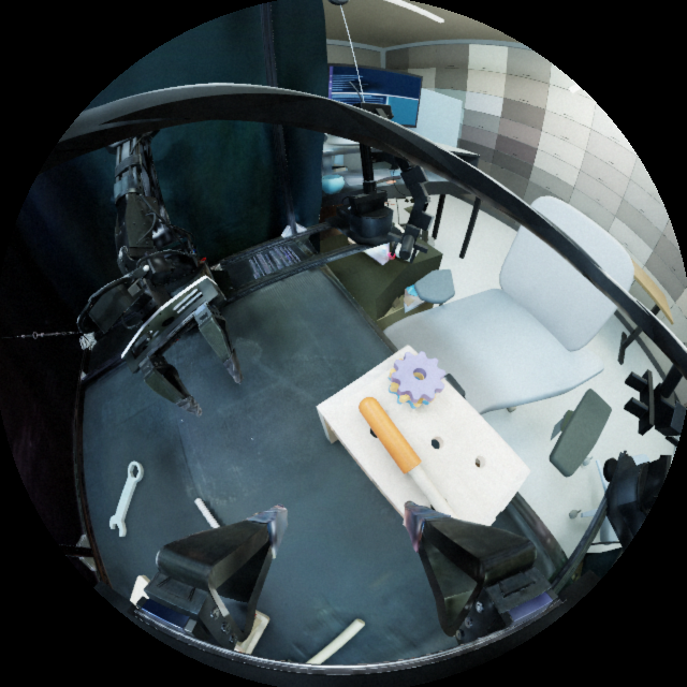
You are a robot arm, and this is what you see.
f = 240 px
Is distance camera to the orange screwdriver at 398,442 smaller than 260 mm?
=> Yes
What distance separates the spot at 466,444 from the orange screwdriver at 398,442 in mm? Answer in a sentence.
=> The segment joining the spot at 466,444 and the orange screwdriver at 398,442 has a length of 76 mm.
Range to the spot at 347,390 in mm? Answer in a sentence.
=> By my estimate, the spot at 347,390 is 241 mm from the camera.
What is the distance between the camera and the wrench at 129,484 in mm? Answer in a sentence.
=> Seen from the camera, the wrench at 129,484 lies at a depth of 251 mm.
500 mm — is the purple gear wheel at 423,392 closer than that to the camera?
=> Yes
